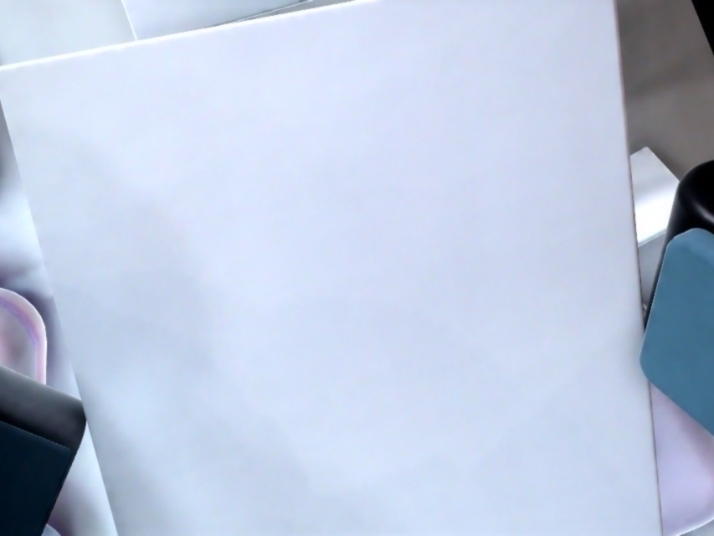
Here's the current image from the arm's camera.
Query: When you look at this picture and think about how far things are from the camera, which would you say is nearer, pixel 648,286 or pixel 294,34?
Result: pixel 294,34
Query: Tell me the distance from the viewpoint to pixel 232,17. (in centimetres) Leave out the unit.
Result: 14.0
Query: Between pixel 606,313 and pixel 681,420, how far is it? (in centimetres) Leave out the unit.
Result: 8.8
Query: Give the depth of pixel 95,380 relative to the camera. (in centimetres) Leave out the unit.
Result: 11.6
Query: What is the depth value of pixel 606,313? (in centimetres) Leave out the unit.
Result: 10.1
